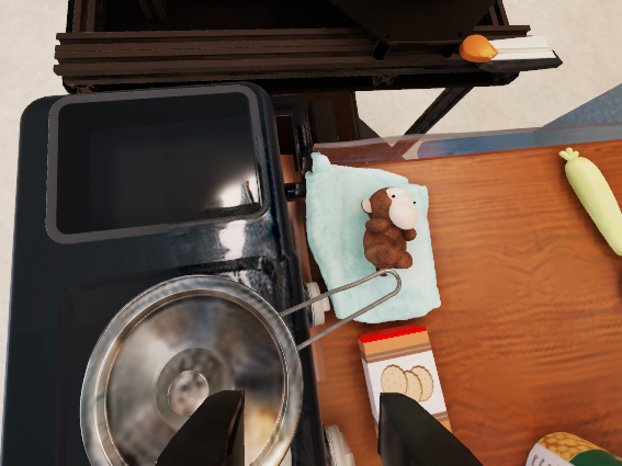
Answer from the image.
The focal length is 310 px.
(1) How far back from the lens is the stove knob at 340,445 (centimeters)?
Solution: 20.1 cm.
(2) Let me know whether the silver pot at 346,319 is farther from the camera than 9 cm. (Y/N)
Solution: Y.
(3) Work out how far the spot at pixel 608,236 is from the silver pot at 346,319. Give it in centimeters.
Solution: 26.0 cm.
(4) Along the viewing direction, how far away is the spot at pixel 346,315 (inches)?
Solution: 9.0 in.
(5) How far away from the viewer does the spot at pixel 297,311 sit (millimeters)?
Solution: 196 mm.
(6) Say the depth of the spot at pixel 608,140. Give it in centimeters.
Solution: 30.1 cm.
